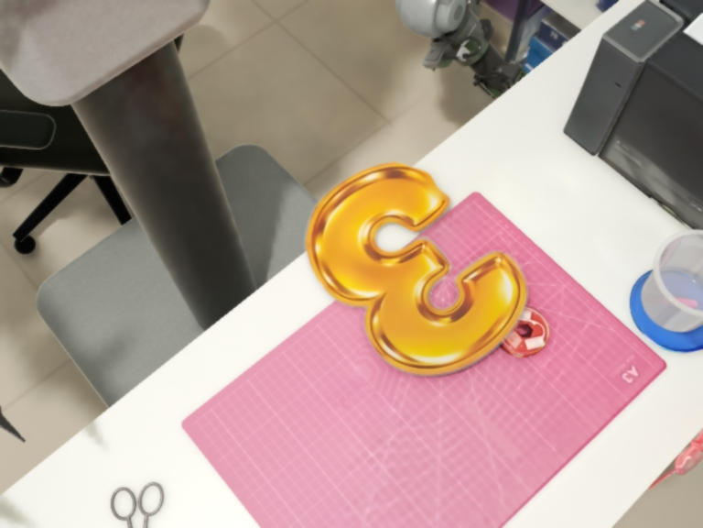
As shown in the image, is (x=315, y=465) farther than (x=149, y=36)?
Yes

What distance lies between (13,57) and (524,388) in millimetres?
599

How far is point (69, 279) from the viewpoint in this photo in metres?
1.441

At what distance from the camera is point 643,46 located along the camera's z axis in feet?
2.594

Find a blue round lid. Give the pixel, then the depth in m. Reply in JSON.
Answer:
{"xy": [688, 346], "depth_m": 0.826}

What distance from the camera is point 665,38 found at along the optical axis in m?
0.794

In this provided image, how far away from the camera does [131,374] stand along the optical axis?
1354mm

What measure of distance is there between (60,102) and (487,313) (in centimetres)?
49.5

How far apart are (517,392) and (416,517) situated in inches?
6.84

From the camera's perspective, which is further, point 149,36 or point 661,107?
point 661,107

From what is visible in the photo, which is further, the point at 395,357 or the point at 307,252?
the point at 307,252

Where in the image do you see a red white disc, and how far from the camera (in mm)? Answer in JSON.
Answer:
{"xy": [527, 344], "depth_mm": 816}

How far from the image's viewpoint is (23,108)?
4.471ft

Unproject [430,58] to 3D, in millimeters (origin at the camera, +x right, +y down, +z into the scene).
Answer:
(123, -319, 1138)

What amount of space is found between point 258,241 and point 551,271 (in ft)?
2.414

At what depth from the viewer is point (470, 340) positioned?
0.818 meters

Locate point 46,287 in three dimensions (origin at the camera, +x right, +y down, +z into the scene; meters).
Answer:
(-0.597, 0.046, 1.434)

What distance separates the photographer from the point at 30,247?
68.29 inches

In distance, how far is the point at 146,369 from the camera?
135.7 centimetres
